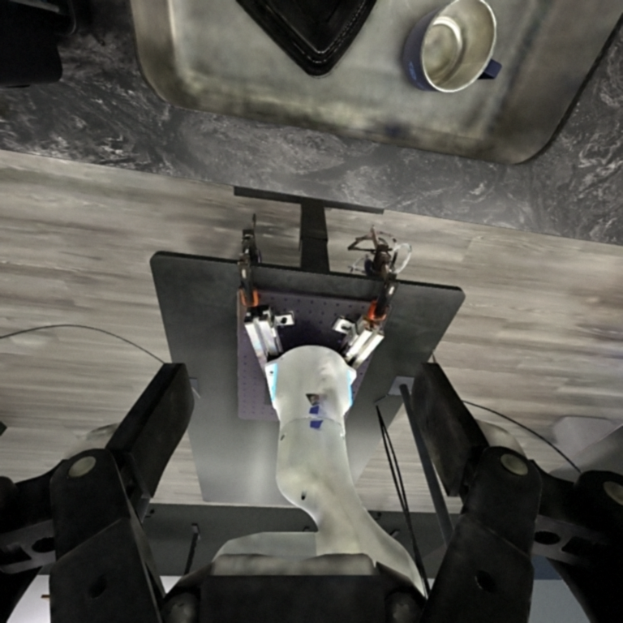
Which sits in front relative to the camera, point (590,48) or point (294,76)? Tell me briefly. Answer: Point (590,48).
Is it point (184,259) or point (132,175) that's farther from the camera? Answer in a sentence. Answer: Point (132,175) sits farther back.
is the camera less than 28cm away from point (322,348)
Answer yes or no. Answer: No
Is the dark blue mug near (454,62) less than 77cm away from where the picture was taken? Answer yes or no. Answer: Yes
